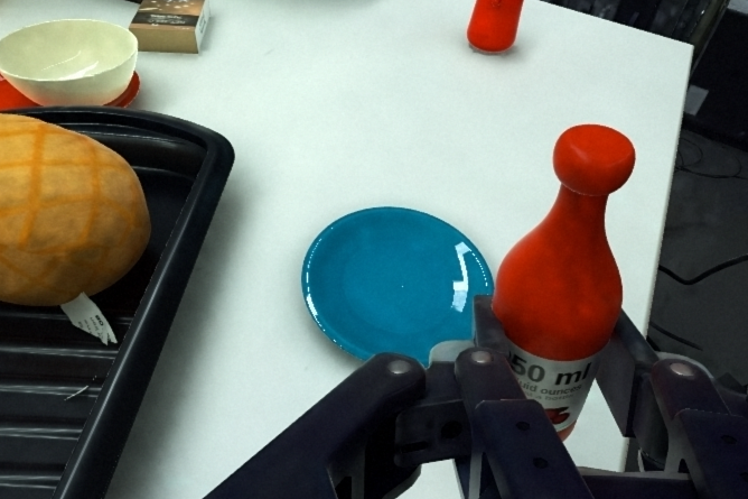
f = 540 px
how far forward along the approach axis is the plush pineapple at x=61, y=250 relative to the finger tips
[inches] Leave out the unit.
1.6
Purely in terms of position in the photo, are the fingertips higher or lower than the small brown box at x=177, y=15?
lower
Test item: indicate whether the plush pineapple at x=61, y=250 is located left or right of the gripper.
left
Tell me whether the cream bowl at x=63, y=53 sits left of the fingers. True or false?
true
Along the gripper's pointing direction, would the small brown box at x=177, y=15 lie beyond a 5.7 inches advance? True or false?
true
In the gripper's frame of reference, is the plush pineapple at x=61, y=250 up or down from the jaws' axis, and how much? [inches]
up by 0.3
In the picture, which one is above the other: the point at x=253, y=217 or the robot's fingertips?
the point at x=253, y=217
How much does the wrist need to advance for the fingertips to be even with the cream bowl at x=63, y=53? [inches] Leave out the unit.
8.8
